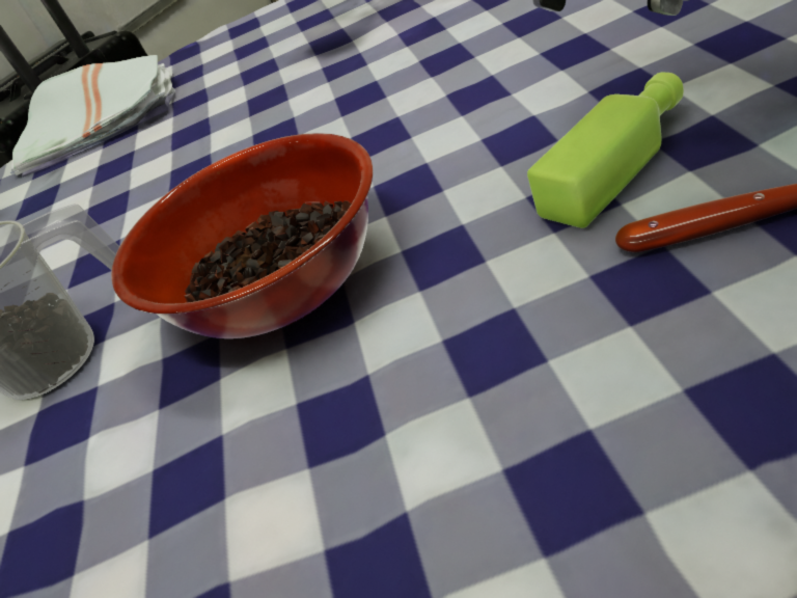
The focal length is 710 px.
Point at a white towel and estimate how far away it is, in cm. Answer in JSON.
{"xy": [136, 92], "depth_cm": 75.8}
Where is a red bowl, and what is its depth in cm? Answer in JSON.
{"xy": [303, 161], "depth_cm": 46.4}
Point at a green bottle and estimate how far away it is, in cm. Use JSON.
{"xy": [602, 137], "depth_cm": 38.4}
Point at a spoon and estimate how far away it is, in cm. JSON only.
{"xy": [778, 197], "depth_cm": 34.0}
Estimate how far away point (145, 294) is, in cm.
41.0
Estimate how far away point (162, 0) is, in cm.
194.6
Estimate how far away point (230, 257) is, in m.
0.44
